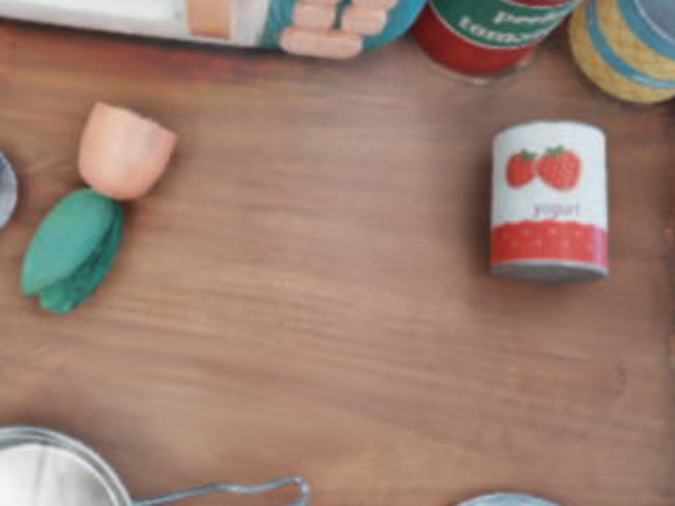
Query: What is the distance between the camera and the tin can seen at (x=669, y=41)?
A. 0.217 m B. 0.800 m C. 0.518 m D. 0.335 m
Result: D. 0.335 m
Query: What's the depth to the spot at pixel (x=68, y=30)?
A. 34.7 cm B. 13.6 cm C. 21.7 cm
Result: A. 34.7 cm
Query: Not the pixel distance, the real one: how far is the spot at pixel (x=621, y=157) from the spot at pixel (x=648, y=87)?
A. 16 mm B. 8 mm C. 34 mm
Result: C. 34 mm
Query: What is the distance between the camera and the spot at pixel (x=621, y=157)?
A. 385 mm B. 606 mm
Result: A. 385 mm
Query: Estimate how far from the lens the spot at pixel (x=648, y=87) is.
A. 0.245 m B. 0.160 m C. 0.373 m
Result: C. 0.373 m
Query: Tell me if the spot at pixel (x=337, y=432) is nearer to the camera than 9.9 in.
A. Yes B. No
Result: B. No
